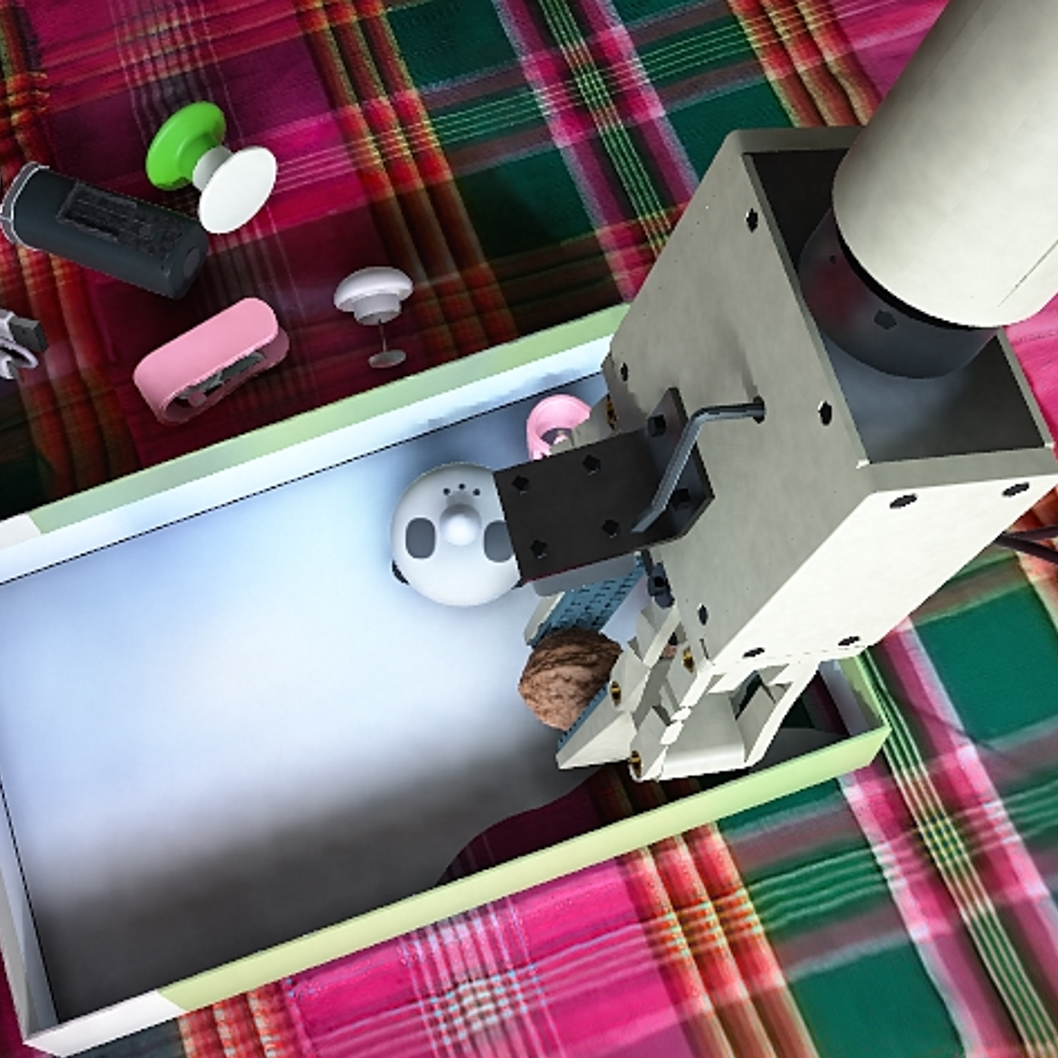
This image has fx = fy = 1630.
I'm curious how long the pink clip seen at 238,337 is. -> Roughly 50 mm
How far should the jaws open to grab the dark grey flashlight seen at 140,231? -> Roughly 28 mm
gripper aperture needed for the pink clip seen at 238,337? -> Roughly 25 mm
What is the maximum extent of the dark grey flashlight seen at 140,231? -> Roughly 73 mm
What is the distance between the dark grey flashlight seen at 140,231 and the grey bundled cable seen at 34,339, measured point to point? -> Roughly 51 mm
